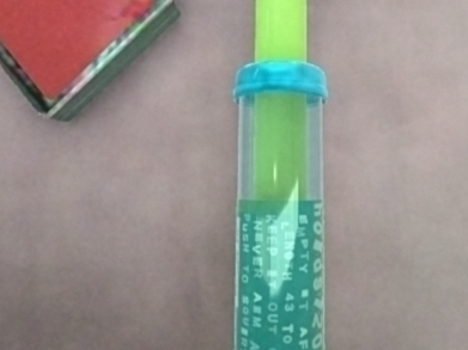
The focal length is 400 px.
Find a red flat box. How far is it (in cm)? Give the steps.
Position in the image: (162, 30)
Edge pixels: (65, 121), (180, 9)
Apparent span = sqrt((180 - 65)**2 + (121 - 9)**2) = 161 px
Actual span ~ 7.7 cm
Depth = focal length * actual span / apparent span = 400 * 7.7 / 161 = 19.1 cm
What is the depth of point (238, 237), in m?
0.126
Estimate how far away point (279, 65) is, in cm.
12.3
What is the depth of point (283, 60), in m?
0.125
